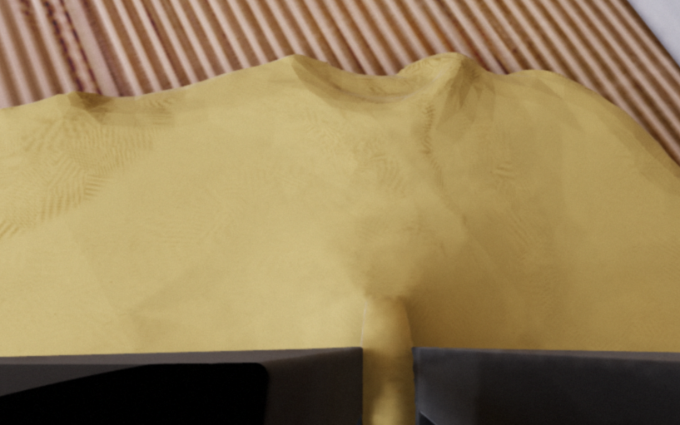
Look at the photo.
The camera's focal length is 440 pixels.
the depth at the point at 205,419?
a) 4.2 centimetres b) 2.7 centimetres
a) 4.2 centimetres
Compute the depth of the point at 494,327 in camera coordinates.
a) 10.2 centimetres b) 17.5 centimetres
a) 10.2 centimetres
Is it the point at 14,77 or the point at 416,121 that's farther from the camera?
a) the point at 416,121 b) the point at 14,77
b) the point at 14,77
